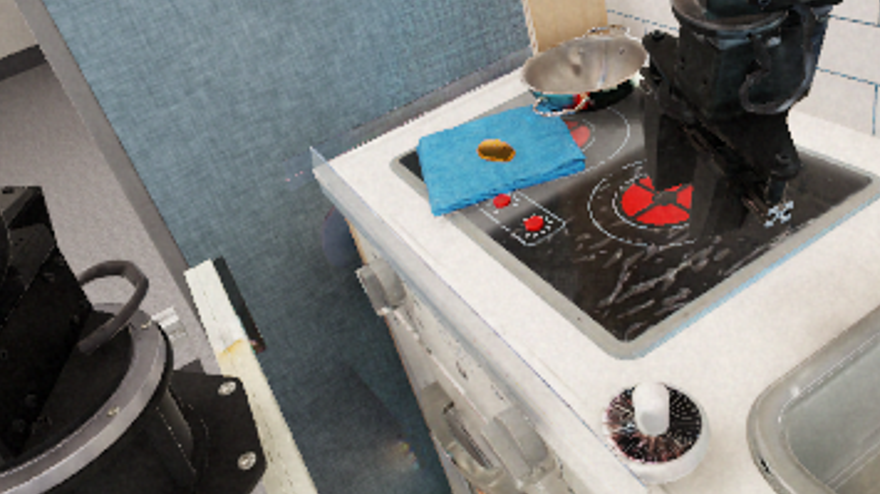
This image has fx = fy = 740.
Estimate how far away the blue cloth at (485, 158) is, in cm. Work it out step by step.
Real size ~ 11.0 cm
Edge pixels: (424, 178), (569, 132)
Apparent size = sqrt((569 - 424)**2 + (178 - 132)**2) = 152 px
Depth = focal length * real size / apparent size = 740 * 11.0 / 152 = 53.6 cm
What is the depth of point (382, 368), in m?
0.83
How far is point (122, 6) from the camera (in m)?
0.57
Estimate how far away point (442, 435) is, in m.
0.54
